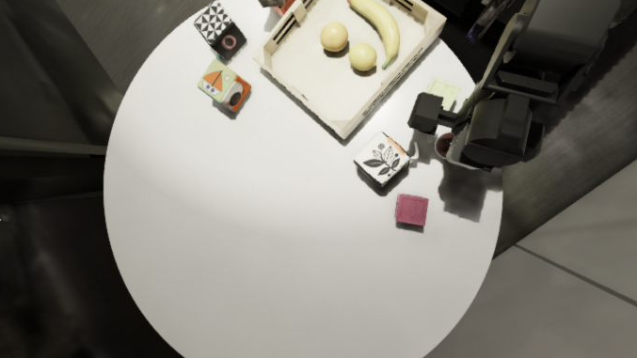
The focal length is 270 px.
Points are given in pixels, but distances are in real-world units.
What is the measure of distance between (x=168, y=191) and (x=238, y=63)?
38.0 cm

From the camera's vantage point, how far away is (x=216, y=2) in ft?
1.903

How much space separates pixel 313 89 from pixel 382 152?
228mm

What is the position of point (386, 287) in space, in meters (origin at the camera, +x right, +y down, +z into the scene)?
(0.142, 0.229, 0.588)

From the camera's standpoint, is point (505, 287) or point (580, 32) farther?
point (505, 287)

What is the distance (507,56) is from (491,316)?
3.038 ft

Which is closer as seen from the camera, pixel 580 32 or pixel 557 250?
pixel 580 32

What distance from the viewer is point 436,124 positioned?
438 millimetres

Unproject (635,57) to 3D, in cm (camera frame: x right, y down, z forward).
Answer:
(122.1, -47.1, 108.5)

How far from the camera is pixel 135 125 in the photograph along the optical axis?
2.374 feet

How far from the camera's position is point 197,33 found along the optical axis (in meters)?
0.682

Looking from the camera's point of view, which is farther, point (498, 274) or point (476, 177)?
point (498, 274)

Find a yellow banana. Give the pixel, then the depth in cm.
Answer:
(383, 20), 54.8 cm

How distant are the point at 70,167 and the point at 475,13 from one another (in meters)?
1.946

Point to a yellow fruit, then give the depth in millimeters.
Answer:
[360, 59], 546 millimeters

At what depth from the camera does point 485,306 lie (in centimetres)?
97.8

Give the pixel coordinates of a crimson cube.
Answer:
[418,205]

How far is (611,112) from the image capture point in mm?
1103

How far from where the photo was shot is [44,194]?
1231mm

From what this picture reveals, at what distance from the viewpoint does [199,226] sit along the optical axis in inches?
26.85
